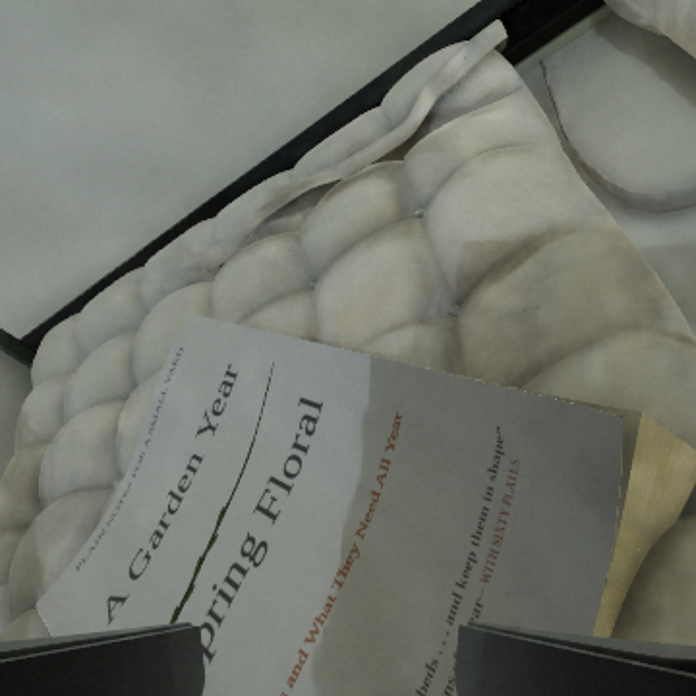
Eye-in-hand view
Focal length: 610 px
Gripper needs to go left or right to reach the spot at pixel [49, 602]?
left
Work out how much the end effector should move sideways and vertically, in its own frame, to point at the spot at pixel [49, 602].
119 mm left, then 106 mm down
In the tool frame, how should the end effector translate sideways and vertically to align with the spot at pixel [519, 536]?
42 mm right, then 11 mm down
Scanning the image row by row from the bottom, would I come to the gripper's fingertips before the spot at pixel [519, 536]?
yes
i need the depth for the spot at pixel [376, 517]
about 174 mm
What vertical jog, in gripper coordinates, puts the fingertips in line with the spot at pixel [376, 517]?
27 mm down
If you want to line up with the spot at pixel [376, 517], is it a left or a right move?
right
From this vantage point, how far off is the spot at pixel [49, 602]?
about 251 mm
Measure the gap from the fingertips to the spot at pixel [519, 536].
about 61 mm
